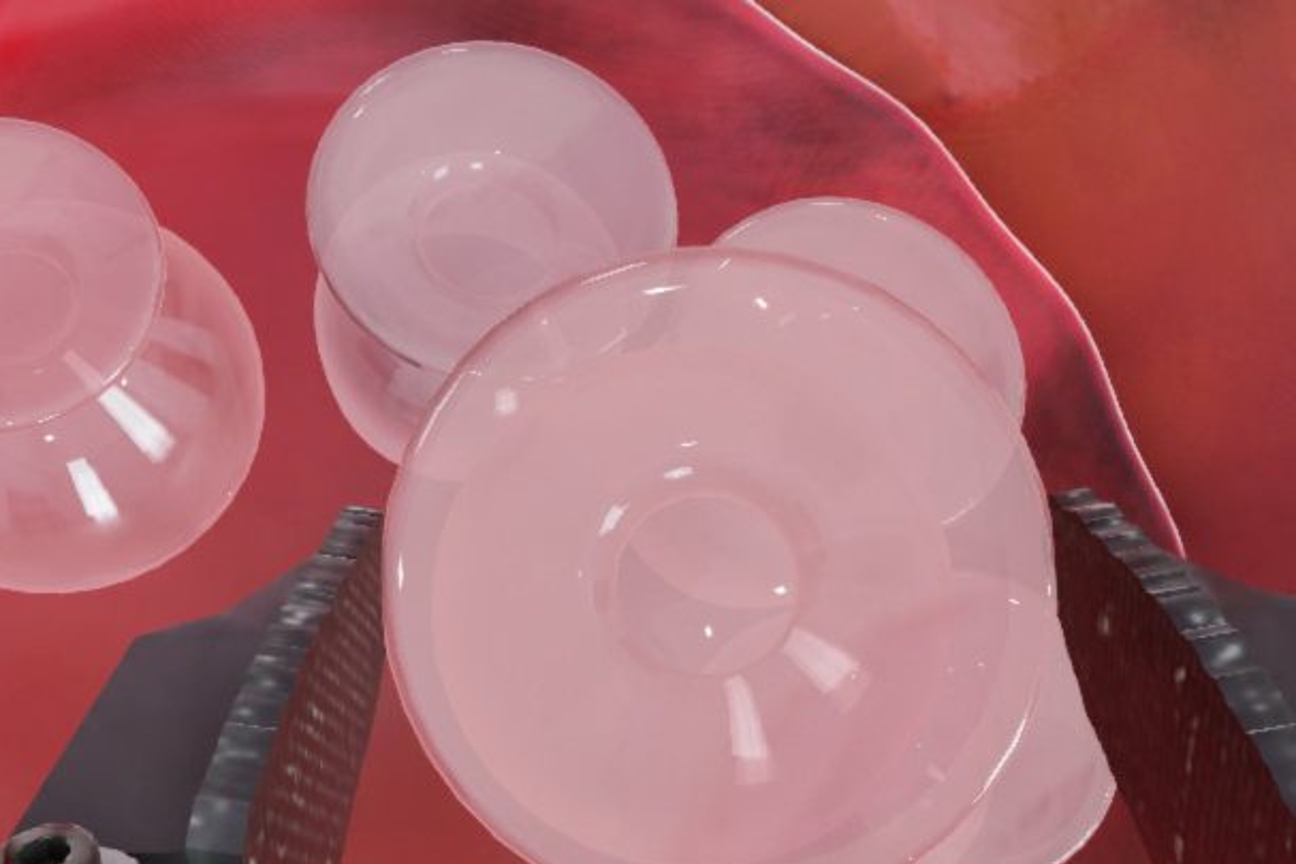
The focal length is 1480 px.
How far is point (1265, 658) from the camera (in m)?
0.097
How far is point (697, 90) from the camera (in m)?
0.344
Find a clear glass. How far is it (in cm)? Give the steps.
Pixel: (694, 545)
Edge pixels: (382, 583), (1056, 583)
Size in pixels = 1056 - 382 = 674 px
Physical size: about 5.8 cm
Depth = focal length * physical size / size in pixels = 1480 * 5.8 / 674 = 12.7 cm
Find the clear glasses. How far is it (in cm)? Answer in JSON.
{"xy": [3, 331], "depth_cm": 25.3}
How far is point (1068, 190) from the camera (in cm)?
37.8
